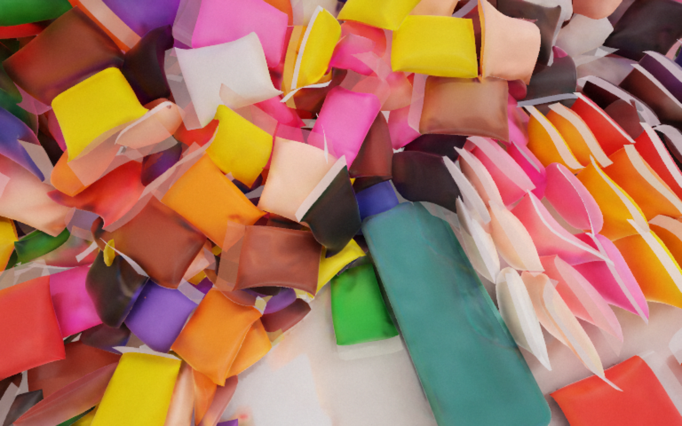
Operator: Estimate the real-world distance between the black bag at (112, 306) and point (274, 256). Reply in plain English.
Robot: Point (274, 256) lies at a distance from the black bag at (112, 306) of about 0.120 m.
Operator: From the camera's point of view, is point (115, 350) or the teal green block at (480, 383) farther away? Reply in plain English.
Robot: For the teal green block at (480, 383) versus point (115, 350), the deeper object is point (115, 350).
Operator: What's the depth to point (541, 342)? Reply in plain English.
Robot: The range from the camera to point (541, 342) is 0.138 m.
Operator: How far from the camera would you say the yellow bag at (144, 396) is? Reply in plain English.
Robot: The depth of the yellow bag at (144, 396) is 0.162 m.
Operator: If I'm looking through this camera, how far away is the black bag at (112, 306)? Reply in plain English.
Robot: Along the camera's viewing axis, the black bag at (112, 306) is 0.164 m out.
